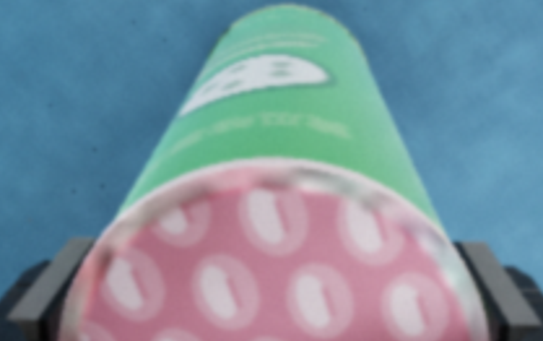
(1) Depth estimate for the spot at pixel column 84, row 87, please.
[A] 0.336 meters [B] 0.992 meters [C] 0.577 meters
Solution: [A]
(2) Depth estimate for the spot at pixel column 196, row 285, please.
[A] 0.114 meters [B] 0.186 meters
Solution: [A]
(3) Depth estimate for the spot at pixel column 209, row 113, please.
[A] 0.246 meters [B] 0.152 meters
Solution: [B]
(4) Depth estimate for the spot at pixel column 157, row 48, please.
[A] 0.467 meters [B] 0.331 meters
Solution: [B]
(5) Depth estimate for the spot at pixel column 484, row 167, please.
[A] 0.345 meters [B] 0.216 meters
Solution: [A]
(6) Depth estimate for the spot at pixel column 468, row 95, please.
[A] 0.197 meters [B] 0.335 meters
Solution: [B]
